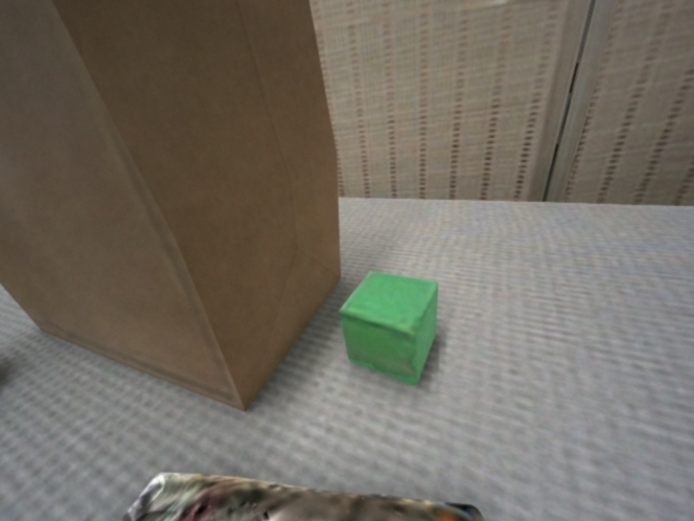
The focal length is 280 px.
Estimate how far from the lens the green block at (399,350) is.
about 17.6 cm
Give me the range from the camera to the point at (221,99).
about 13.7 cm
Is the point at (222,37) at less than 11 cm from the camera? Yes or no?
no
